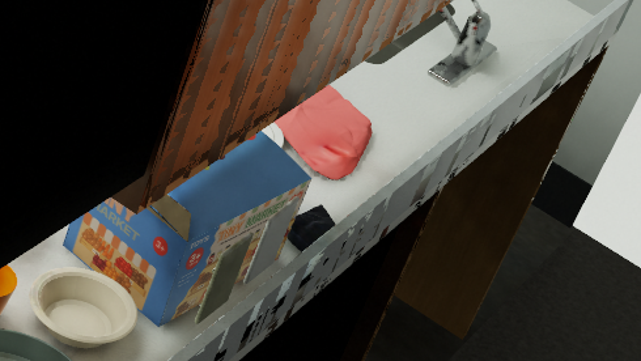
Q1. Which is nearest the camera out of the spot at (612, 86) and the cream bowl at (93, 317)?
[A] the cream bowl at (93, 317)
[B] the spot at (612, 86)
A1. [A]

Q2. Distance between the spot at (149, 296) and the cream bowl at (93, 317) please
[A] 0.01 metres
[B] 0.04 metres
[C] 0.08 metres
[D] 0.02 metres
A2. [C]

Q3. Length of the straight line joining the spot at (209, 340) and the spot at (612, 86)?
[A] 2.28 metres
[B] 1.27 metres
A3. [A]

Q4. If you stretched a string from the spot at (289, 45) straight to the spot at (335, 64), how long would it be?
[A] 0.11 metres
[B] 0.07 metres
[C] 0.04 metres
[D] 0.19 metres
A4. [D]

